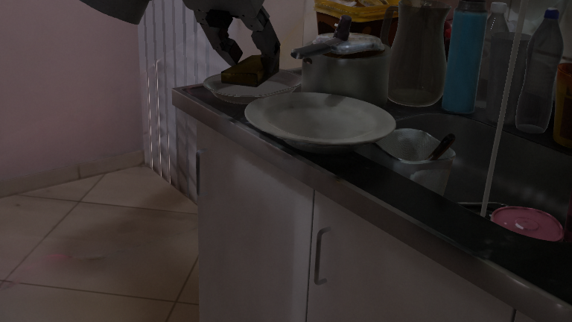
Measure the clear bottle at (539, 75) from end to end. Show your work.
Actual size ≈ 20.3 cm
Endpoints: (528, 132), (551, 19)
Apparent size = sqrt((551 - 528)^2 + (132 - 19)^2) = 115 px
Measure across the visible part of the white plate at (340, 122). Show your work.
Actual size ≈ 25.4 cm
Endpoints: (244, 112), (396, 125)
Apparent size = sqrt((396 - 244)^2 + (125 - 112)^2) = 153 px
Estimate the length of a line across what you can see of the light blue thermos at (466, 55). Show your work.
Actual size ≈ 6.3 cm
Endpoints: (448, 53), (481, 58)
Apparent size = sqrt((481 - 448)^2 + (58 - 53)^2) = 33 px
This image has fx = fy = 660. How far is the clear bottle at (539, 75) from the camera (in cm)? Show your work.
Distance = focal length * actual size / apparent size = 660 * 20.3 / 115 = 116.5 cm
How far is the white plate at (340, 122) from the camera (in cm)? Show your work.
Distance = focal length * actual size / apparent size = 660 * 25.4 / 153 = 109.6 cm
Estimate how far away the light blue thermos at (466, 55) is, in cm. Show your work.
Distance = focal length * actual size / apparent size = 660 * 6.3 / 33 = 126.0 cm
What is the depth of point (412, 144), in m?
1.186
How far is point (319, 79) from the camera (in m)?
1.238
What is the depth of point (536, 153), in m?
1.165
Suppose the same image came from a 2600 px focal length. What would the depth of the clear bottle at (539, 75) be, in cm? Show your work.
Distance = focal length * actual size / apparent size = 2600 * 20.3 / 115 = 459.0 cm
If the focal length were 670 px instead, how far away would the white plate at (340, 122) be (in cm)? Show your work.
Distance = focal length * actual size / apparent size = 670 * 25.4 / 153 = 111.2 cm
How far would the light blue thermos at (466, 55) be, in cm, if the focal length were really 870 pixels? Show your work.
Distance = focal length * actual size / apparent size = 870 * 6.3 / 33 = 166.1 cm
